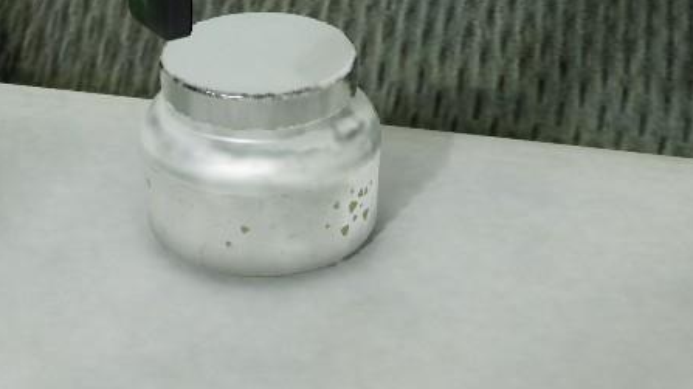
<question>For this image, determine the depth of the silver cylinder @ (219,90). Use cm.</question>
<answer>48.0</answer>
<question>Looking at this photo, is the spot at (112,165) farther from the camera than the spot at (282,382)?</question>
<answer>yes</answer>
<question>Which has more distance from the camera: the spot at (89,155) or the spot at (682,130)?</question>
<answer>spot at (682,130)</answer>
